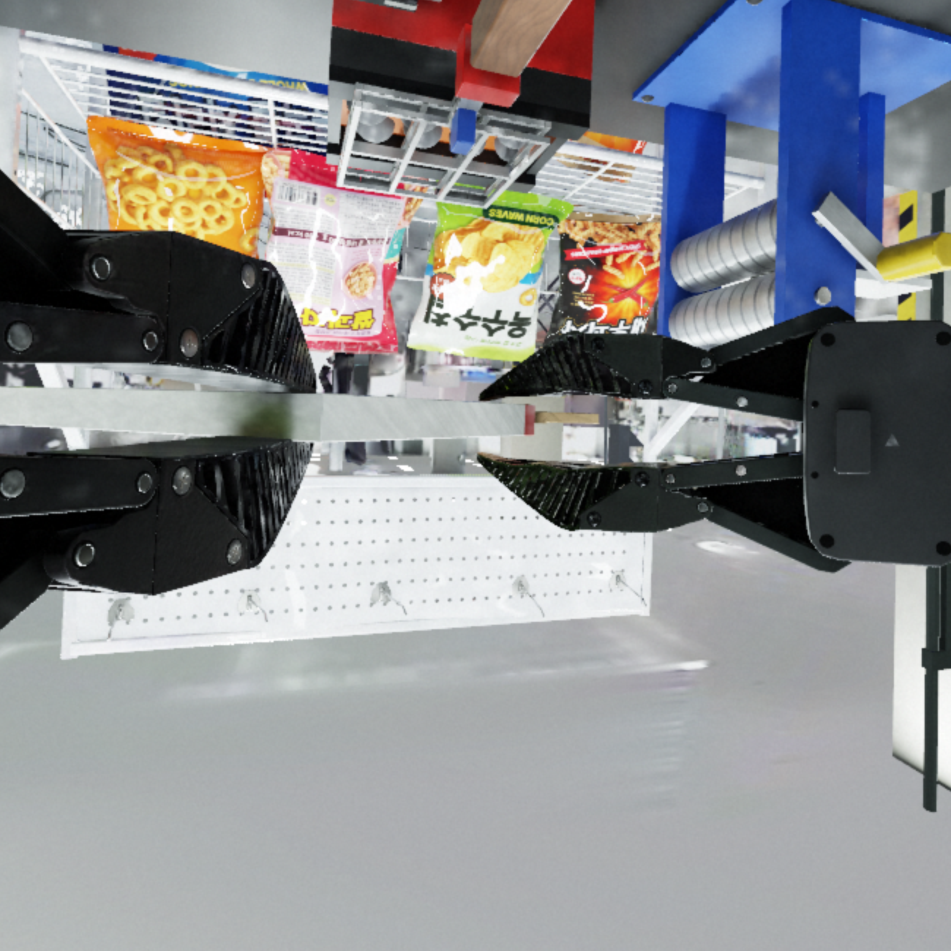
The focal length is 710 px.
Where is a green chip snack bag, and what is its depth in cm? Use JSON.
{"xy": [498, 245], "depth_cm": 83.1}
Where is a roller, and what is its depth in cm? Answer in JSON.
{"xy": [809, 234], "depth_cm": 42.7}
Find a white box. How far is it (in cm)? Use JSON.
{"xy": [353, 423], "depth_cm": 18.2}
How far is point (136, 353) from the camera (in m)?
0.117
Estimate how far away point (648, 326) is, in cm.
96.0
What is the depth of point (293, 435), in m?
0.175
